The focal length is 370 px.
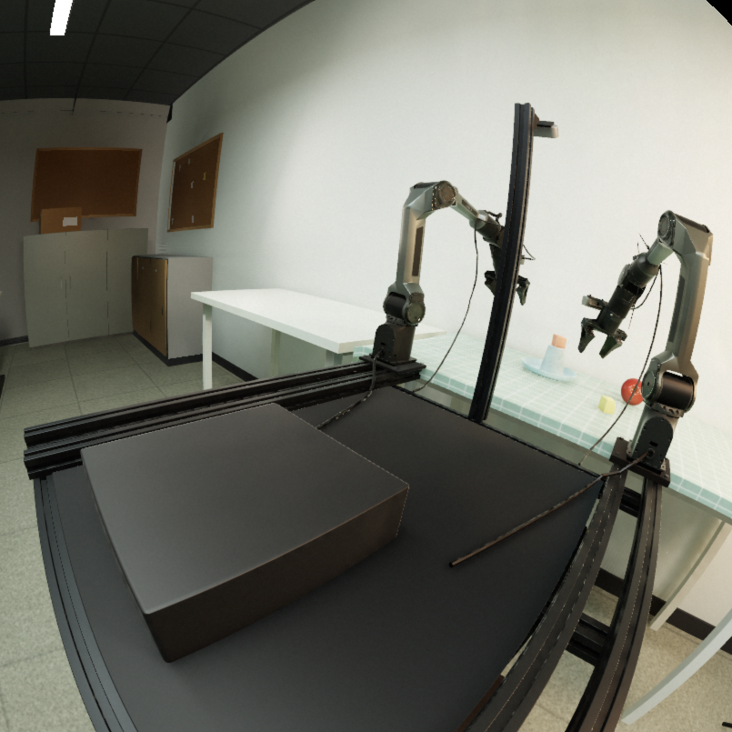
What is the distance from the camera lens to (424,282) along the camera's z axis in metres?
1.563

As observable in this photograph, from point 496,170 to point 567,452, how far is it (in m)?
1.082

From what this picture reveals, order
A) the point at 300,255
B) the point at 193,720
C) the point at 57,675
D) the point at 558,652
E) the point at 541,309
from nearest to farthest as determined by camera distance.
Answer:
the point at 193,720
the point at 558,652
the point at 57,675
the point at 541,309
the point at 300,255

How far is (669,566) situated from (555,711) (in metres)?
0.697

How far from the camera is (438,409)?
72.9 centimetres

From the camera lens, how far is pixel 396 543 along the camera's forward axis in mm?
356

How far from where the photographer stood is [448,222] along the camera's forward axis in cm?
143.6

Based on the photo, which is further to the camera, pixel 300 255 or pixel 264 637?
pixel 300 255

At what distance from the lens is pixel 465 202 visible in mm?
840

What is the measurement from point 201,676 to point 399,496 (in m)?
0.234

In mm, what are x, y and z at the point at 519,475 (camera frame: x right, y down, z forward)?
(236, 160, 519)

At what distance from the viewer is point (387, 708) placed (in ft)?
0.591

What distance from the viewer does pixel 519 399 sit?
782 millimetres

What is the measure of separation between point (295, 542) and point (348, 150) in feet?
6.337

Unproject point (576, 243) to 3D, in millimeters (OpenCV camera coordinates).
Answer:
(728, -431, 1108)

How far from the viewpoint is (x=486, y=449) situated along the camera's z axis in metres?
0.587

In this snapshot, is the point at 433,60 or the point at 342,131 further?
the point at 342,131
